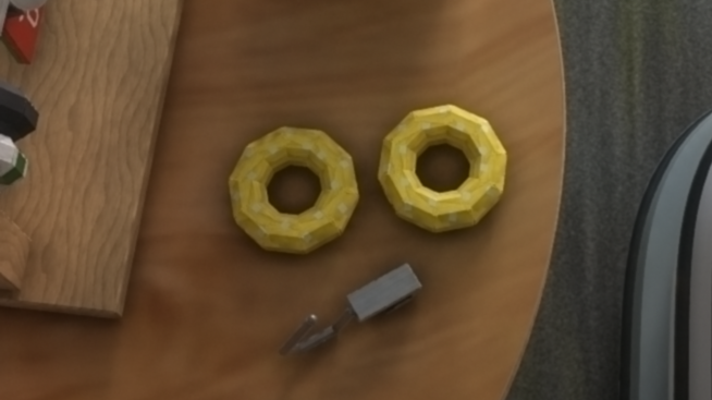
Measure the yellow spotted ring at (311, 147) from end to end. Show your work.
Real size: about 5.6 cm
Endpoints: (235, 221), (351, 160)
Size in pixels = sqrt((351 - 235)^2 + (221 - 160)^2) = 131 px
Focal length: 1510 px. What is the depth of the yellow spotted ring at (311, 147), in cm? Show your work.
Depth = focal length * real size / size in pixels = 1510 * 5.6 / 131 = 64.5 cm
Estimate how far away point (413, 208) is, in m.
0.64
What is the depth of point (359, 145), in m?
0.67
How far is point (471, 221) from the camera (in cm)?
64.2
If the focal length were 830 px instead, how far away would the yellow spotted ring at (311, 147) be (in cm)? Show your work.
Depth = focal length * real size / size in pixels = 830 * 5.6 / 131 = 35.5 cm
